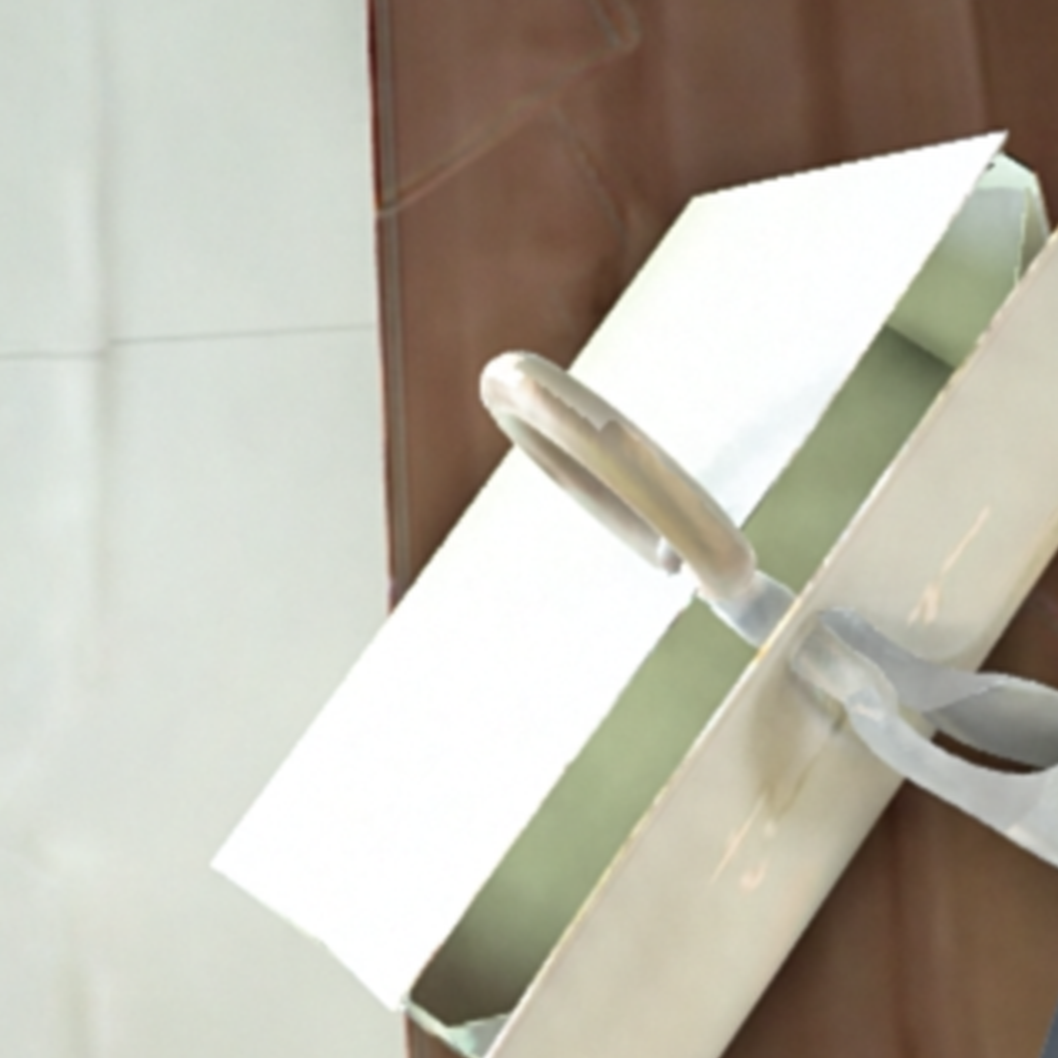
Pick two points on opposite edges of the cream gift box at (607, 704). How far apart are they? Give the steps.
Physical size ≈ 14.3 cm
Edge pixels: (403, 1011), (986, 137)
Size in pixels = √((986 - 403)² + (1011 - 137)²) = 1051 px
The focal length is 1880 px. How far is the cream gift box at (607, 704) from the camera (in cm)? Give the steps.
Depth = focal length × physical size / size in pixels = 1880 × 14.3 / 1051 = 25.6 cm
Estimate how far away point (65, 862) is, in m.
1.170
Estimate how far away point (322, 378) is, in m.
1.225
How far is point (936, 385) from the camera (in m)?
0.288
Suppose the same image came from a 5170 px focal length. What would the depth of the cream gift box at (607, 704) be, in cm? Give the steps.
Depth = focal length × physical size / size in pixels = 5170 × 14.3 / 1051 = 70.3 cm
